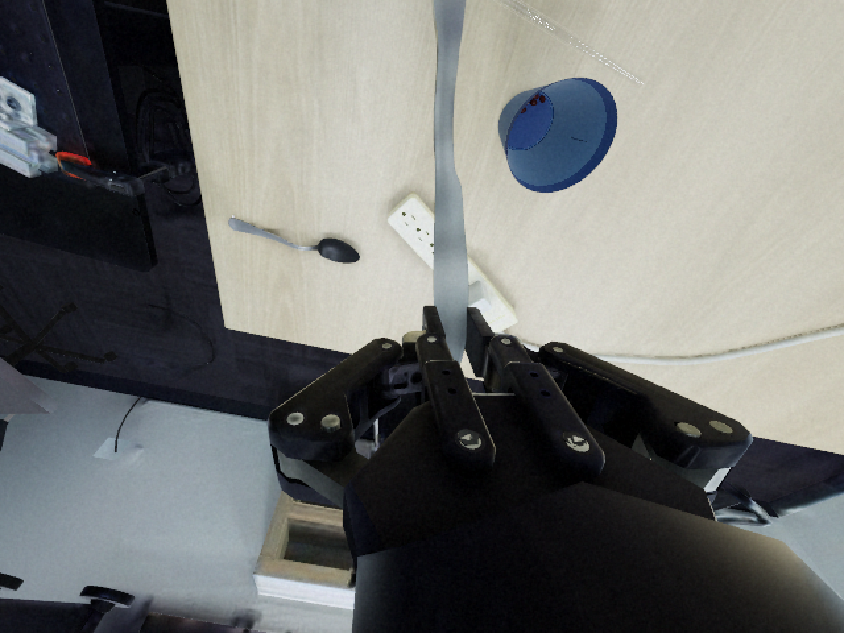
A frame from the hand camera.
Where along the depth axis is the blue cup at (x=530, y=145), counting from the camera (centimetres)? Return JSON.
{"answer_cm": 36.7}
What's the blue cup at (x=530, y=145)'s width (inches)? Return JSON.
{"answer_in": 4.7}
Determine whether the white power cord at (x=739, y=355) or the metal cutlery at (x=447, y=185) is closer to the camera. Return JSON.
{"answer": "metal cutlery"}
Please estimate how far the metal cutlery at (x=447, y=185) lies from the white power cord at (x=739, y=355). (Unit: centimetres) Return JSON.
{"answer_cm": 66.1}
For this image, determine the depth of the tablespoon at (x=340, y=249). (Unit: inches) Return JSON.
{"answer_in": 18.7}
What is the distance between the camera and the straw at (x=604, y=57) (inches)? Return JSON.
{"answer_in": 12.1}
